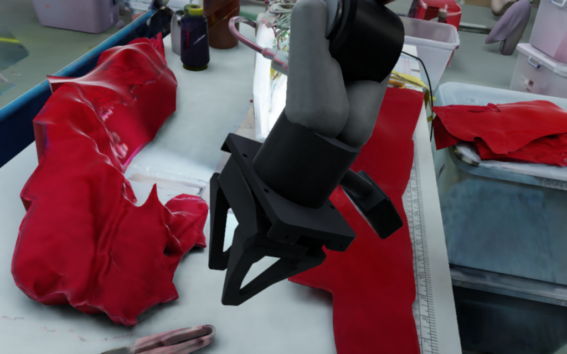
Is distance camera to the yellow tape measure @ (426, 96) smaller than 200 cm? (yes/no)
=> yes
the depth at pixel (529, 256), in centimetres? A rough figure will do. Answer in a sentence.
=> Pixel (529, 256) lies at roughly 102 cm from the camera.
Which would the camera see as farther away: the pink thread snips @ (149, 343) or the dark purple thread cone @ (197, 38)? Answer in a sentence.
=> Seen from the camera, of the pink thread snips @ (149, 343) and the dark purple thread cone @ (197, 38) the further one is the dark purple thread cone.
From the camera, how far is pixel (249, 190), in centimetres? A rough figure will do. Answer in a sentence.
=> The depth of pixel (249, 190) is 27 cm.
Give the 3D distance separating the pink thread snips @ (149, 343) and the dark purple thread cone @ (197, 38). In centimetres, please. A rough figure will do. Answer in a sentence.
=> In the real scene, the pink thread snips @ (149, 343) and the dark purple thread cone @ (197, 38) are separated by 57 cm, point to point.
